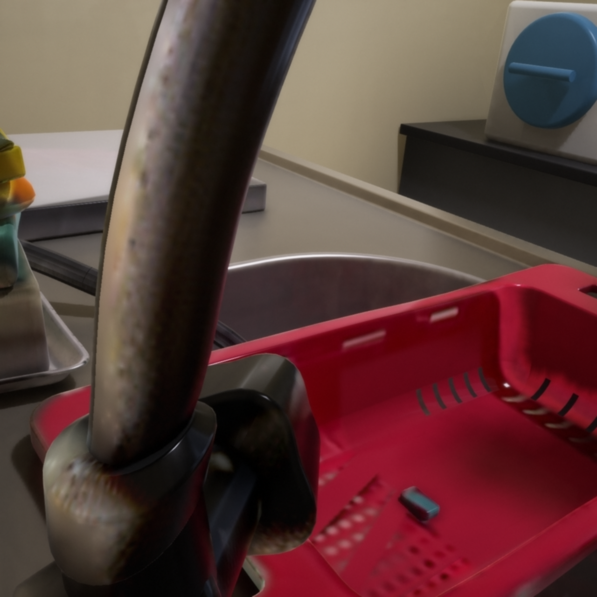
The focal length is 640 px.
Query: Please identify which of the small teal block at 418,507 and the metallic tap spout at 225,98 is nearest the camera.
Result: The metallic tap spout.
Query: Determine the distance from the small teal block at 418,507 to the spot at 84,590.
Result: 291 mm.
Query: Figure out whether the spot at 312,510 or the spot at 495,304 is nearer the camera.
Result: The spot at 312,510.
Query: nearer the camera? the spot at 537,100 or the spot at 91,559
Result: The spot at 91,559.
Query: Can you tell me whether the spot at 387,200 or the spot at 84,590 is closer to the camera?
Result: The spot at 84,590.
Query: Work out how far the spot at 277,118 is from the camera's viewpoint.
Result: 1657 mm.
